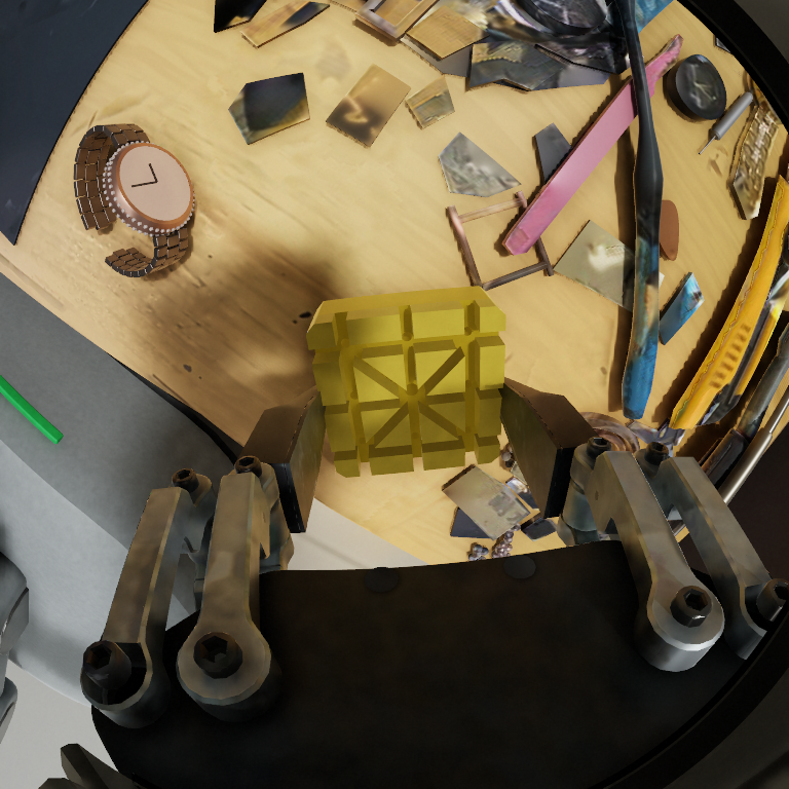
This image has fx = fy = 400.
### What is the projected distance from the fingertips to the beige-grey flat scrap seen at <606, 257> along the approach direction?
Looks like 2.3 cm.

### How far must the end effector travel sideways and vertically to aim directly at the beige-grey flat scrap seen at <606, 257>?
Slide 8.2 cm to the right and 4.7 cm up.

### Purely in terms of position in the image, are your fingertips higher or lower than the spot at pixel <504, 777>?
In the image, the fingertips appear higher than the spot at pixel <504, 777>.

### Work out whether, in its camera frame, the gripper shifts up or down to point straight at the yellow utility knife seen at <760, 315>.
That's a move up.

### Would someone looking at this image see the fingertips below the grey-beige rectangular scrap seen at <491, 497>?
No.

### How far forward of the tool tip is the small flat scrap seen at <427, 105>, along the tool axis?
2.3 cm.

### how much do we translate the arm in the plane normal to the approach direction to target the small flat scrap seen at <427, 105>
Slide 0.7 cm to the right and 10.1 cm up.

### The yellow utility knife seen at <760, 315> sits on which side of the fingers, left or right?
I'd say right.

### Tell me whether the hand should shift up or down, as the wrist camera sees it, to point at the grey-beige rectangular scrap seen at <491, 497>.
In the picture, down.

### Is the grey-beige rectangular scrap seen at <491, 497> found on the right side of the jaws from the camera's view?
yes

